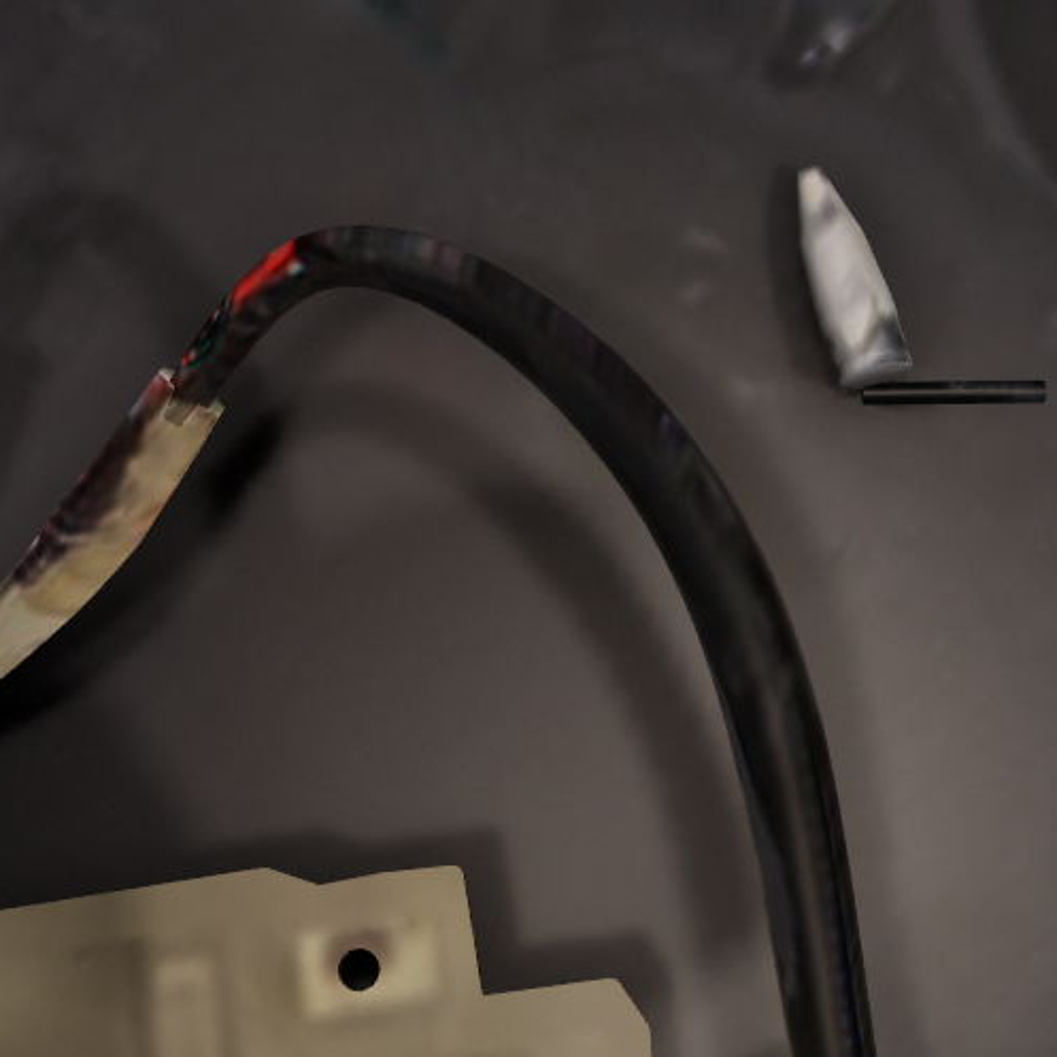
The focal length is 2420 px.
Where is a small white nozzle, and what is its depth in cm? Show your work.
Position in the image: (828, 241)
Opposite edges: (807, 168), (879, 382)
Apparent size = sqrt((879 - 807)^2 + (382 - 168)^2) = 226 px
Physical size ≈ 2.2 cm
Depth = focal length * physical size / apparent size = 2420 * 2.2 / 226 = 23.6 cm
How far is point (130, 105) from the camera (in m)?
0.23
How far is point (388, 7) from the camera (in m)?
0.23
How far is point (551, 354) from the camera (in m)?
0.17
